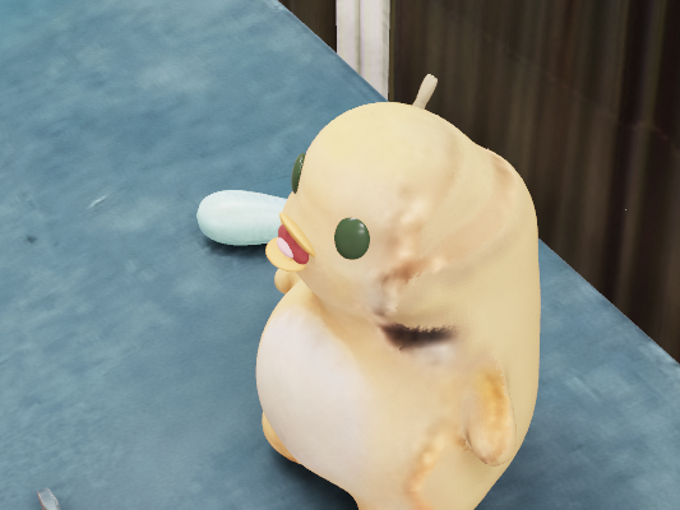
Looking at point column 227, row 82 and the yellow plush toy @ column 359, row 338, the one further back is point column 227, row 82.
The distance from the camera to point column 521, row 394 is 734 mm.
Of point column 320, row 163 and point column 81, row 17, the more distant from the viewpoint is point column 81, row 17.
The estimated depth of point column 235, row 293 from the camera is 903 mm.
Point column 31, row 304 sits 898 mm from the camera.
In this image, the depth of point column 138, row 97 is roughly 1058 mm.
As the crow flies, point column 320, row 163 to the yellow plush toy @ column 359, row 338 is 80 mm.
